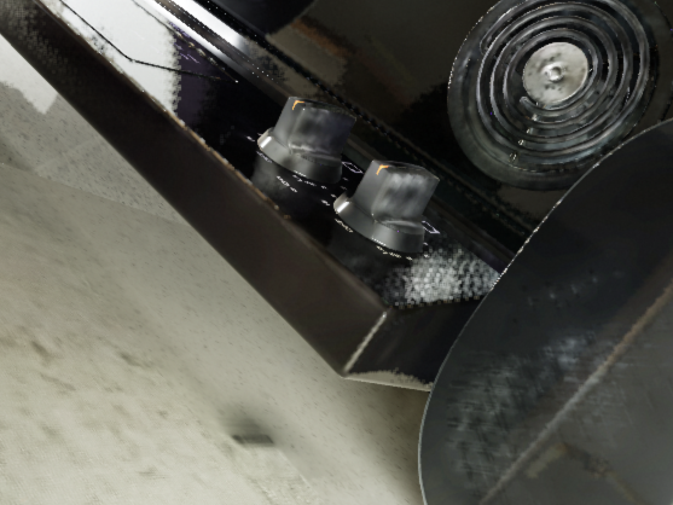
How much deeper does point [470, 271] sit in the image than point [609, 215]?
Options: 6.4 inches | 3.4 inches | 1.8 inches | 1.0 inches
3.4 inches
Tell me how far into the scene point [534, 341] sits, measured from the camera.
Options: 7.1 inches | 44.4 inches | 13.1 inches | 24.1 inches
13.1 inches
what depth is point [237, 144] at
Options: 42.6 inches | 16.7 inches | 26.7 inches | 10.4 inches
16.7 inches
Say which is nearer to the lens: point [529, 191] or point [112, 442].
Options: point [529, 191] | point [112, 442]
point [112, 442]
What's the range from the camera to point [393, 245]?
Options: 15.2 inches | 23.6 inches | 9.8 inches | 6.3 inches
15.2 inches
